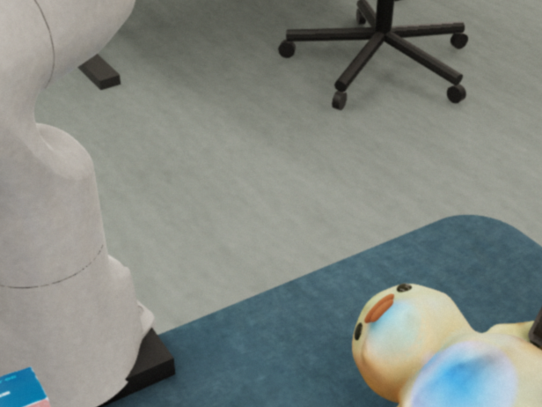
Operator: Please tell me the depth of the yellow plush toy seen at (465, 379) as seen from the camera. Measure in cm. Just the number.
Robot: 58
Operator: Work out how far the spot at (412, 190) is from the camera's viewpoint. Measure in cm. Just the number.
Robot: 228
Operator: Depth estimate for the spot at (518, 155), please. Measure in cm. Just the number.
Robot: 241
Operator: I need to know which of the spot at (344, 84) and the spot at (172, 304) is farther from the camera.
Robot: spot at (344, 84)
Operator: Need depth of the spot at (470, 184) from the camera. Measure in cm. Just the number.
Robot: 230
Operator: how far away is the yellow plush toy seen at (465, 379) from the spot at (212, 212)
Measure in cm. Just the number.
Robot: 165
